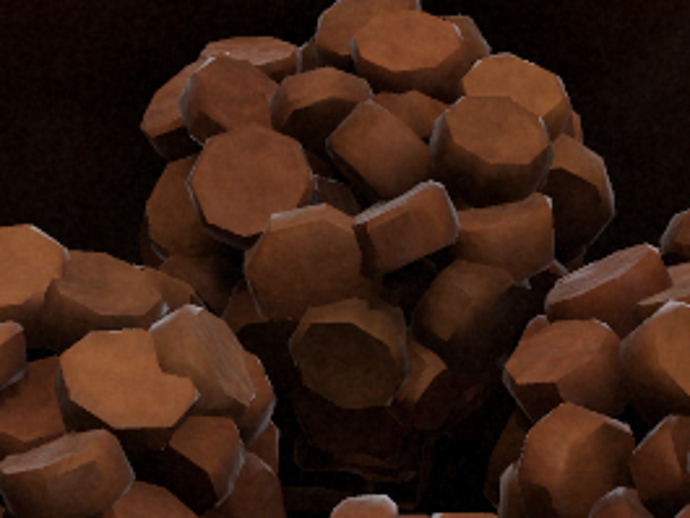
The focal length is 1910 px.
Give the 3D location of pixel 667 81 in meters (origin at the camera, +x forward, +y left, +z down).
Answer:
(0.133, -0.022, -0.012)

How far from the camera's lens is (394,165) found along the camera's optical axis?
116 millimetres

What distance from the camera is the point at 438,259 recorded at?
0.116 metres

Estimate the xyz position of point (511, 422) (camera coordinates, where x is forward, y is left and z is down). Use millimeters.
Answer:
(118, -10, 10)

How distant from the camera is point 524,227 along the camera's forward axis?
114 millimetres

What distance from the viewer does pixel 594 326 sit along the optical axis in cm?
10.8

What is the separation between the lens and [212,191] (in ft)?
0.376

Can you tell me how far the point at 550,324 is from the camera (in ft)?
0.367

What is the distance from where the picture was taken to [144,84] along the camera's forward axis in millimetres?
135

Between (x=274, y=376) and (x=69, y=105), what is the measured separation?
0.028 m

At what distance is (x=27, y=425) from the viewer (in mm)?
103

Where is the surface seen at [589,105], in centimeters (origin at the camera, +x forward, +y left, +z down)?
(13.8, -1.8, -1.1)

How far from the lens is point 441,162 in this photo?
0.116 m
